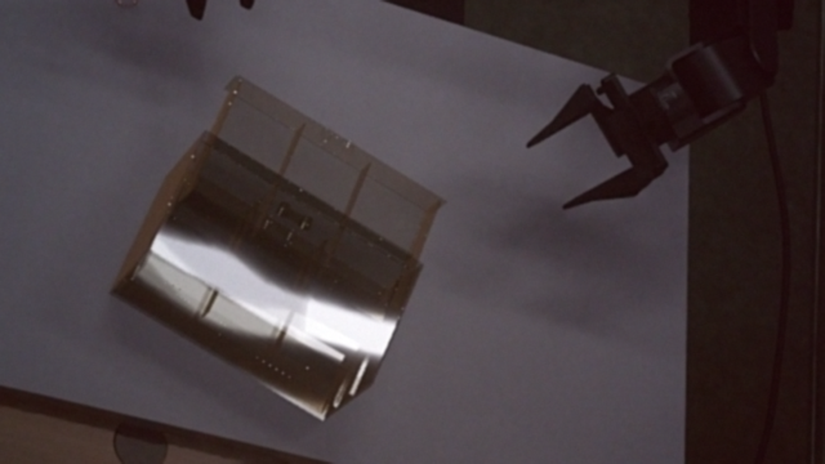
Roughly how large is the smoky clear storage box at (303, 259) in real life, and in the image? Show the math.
Physical size: about 24.6 cm
Endpoints: (165, 177), (400, 317)
Size in the image = sqrt((400 - 165)^2 + (317 - 177)^2) = 274 px
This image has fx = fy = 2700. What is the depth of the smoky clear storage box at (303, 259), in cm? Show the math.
Distance from the camera = focal length * physical size / size in the image = 2700 * 24.6 / 274 = 242.4 cm
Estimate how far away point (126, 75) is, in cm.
251.2
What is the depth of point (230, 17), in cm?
259.2
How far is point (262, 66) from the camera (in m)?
2.588
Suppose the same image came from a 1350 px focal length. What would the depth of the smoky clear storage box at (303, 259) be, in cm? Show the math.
Distance from the camera = focal length * physical size / size in the image = 1350 * 24.6 / 274 = 121.2 cm
